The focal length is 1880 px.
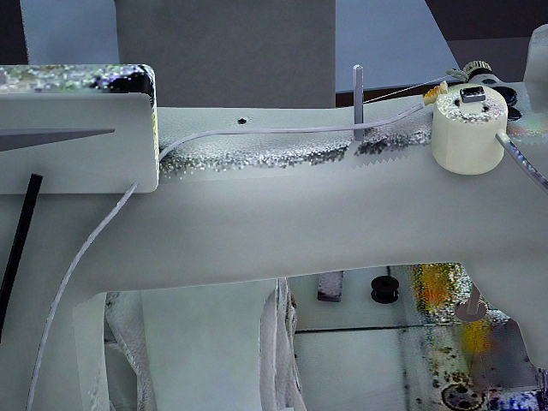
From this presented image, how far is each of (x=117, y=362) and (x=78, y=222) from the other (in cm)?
21.7

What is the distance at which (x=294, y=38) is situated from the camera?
1414mm

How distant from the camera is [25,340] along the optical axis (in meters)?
0.979

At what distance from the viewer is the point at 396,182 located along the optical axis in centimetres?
95.4

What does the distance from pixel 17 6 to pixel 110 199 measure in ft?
7.039

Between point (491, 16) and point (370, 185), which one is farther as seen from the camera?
point (491, 16)

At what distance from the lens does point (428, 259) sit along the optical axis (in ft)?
3.235

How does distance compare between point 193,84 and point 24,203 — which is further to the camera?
point 193,84

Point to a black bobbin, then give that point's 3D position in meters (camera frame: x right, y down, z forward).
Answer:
(387, 296), at (0.072, 0.058, 1.192)

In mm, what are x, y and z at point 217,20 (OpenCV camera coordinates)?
(-43, -138, 1401)

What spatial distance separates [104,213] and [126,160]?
0.042m

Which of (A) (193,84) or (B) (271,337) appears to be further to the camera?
(A) (193,84)

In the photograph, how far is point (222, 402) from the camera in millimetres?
1057

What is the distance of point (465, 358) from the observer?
1143 mm

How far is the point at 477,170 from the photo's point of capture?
3.096 feet

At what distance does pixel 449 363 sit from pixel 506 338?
43 millimetres

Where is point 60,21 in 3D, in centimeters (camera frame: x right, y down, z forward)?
(-23.5, -20.2, 206.1)

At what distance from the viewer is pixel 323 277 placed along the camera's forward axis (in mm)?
1207
